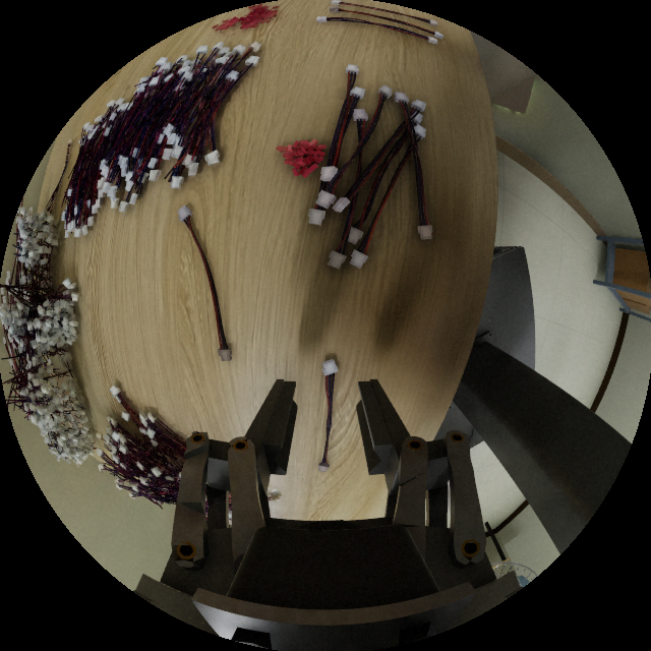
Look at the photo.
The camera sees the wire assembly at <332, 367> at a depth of 16 cm.
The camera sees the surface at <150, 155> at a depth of 11 cm.
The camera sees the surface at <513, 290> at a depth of 45 cm.
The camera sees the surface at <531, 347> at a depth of 50 cm.
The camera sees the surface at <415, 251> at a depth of 14 cm.
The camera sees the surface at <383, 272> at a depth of 15 cm.
